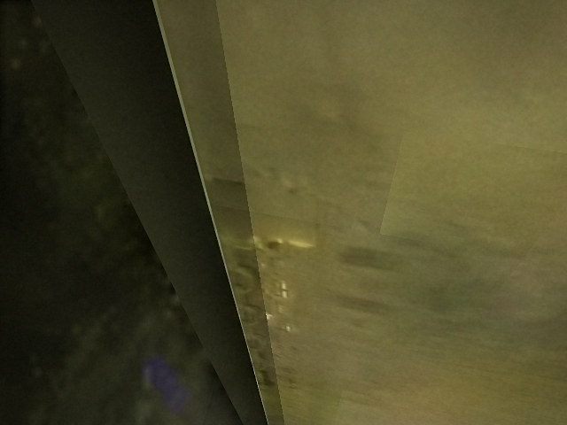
### Point (143, 138) closer than point (405, 416)?
Yes.

### Give me the range from the camera to point (270, 363). Report lengths in inches.
11 in.

### In this picture, how far from the camera is point (179, 414) (inches)?
10 in.

### depth of point (517, 329) relative to point (340, 142), how much more
Report lengths in inches.
2 in.

